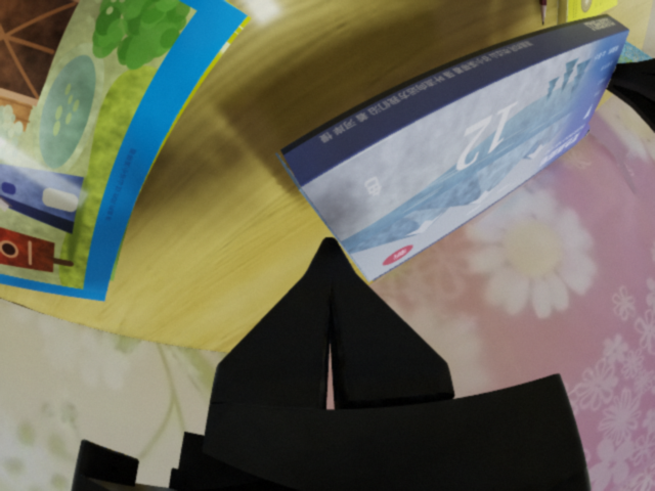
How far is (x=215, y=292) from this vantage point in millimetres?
244

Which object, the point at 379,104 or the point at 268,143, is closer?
the point at 379,104

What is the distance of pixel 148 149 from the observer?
8.2cm

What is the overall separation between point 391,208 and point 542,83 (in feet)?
0.24

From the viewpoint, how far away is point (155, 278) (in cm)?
19.4

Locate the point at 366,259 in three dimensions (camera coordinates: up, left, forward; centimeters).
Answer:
(-0.6, -1.7, 12.3)

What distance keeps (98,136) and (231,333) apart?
11.87 inches

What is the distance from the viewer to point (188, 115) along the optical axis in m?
0.12

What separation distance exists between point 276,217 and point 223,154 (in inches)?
2.77

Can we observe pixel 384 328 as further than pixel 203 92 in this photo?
No

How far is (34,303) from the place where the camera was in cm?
13.9

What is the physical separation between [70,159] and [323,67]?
4.98 inches

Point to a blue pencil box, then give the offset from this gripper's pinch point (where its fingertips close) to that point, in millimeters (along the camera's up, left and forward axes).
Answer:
[412, 163], offset (25, -24, -41)

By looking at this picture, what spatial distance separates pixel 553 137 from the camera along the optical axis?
4.29 inches

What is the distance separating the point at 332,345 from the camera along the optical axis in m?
0.10

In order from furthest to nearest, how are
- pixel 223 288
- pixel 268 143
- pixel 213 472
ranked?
1. pixel 223 288
2. pixel 268 143
3. pixel 213 472

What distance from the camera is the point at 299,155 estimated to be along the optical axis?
6.9cm

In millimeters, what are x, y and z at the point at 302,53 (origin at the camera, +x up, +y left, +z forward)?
(97, 13, 119)
